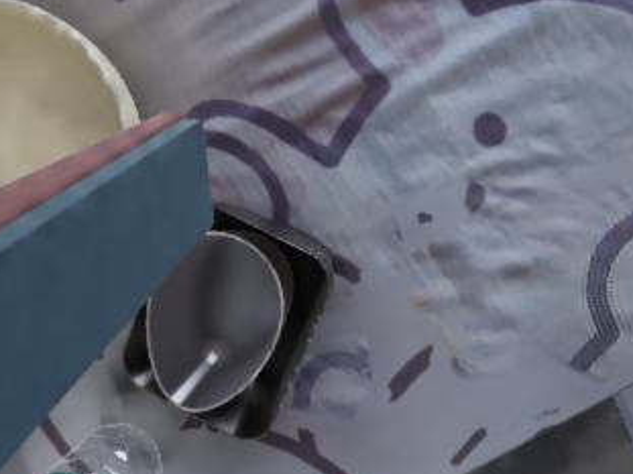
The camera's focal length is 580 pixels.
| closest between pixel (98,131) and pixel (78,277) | pixel (78,277) |
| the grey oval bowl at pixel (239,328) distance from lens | 418mm |
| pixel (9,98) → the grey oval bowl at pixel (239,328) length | 217mm |
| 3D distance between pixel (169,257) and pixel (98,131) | 346mm |
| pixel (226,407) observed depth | 404mm |
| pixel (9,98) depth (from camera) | 424mm |
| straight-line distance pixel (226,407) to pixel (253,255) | 97mm |
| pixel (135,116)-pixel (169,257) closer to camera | pixel (169,257) |
